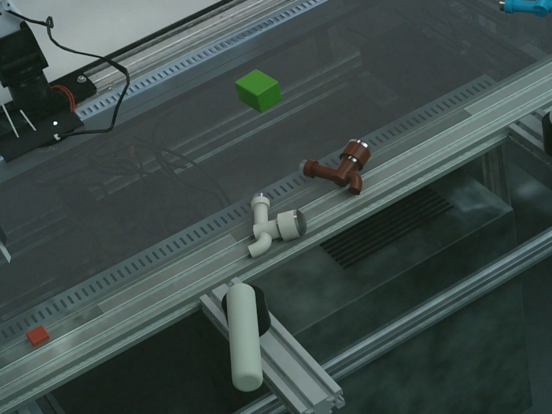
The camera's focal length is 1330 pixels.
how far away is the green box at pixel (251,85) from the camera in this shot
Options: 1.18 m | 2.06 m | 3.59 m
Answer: 2.06 m
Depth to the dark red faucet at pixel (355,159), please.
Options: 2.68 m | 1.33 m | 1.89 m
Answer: 1.89 m
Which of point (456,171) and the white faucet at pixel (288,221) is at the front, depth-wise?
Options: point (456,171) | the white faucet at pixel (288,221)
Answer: the white faucet at pixel (288,221)
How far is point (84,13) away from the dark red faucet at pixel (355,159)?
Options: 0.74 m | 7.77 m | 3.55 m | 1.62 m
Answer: 0.74 m
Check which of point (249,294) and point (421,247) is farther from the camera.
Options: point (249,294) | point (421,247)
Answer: point (421,247)
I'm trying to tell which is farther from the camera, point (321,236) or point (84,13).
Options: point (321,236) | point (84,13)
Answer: point (84,13)
